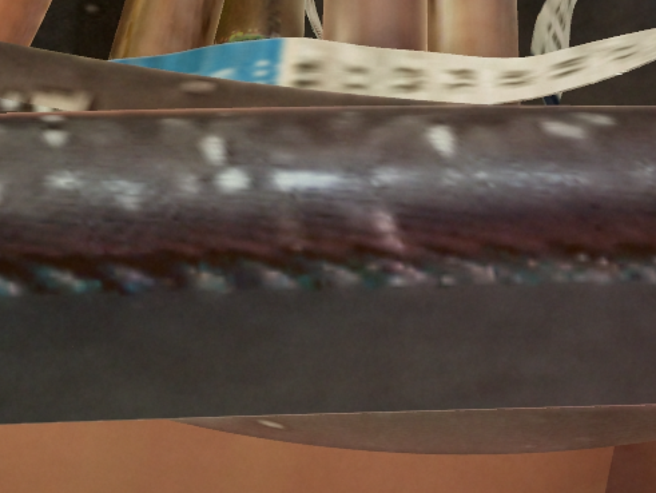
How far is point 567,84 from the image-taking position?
1.362ft

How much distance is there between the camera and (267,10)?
1.714 feet

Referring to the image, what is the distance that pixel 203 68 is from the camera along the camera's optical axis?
431 millimetres

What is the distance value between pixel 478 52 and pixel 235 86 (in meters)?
0.205

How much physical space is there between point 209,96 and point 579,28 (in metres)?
0.316

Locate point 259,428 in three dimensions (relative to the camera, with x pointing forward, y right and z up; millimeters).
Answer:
(359, -10, -27)

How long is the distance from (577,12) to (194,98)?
320mm

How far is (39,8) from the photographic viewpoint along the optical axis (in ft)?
1.472

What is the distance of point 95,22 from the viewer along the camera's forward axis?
0.543 m

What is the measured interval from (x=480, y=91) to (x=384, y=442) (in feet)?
0.278

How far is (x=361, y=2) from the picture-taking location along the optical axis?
444 mm

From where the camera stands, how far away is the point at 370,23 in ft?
1.439

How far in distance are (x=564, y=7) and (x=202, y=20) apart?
0.090 metres

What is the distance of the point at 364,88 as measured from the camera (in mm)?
421

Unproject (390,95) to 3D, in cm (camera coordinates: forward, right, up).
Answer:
(42.0, 1.1, 2.7)

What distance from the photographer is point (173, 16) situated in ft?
1.608

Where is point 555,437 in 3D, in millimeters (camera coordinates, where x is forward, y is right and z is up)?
(354, 34, -28)
